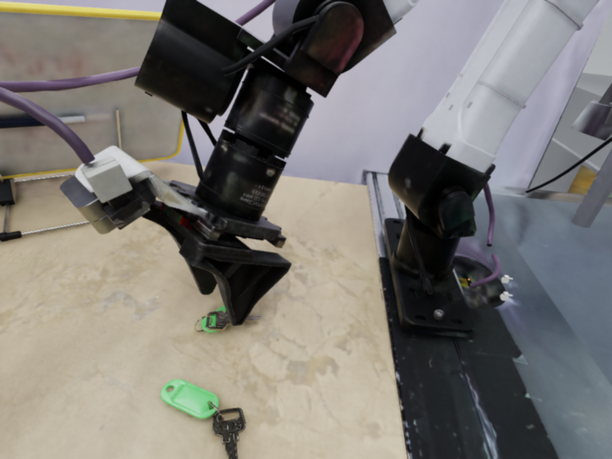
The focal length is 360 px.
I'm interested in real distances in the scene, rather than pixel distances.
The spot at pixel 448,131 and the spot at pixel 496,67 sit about 6.0 cm from each other.
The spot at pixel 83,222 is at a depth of 47.1 cm.
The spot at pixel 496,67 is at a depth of 29.9 cm.
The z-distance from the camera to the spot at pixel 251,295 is 33.2 cm.
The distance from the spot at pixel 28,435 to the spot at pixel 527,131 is 76.7 cm.
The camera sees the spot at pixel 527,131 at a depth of 63.8 cm.
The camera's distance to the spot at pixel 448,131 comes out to 32.7 cm.
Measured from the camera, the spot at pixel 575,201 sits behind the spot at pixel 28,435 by 39.9 cm.
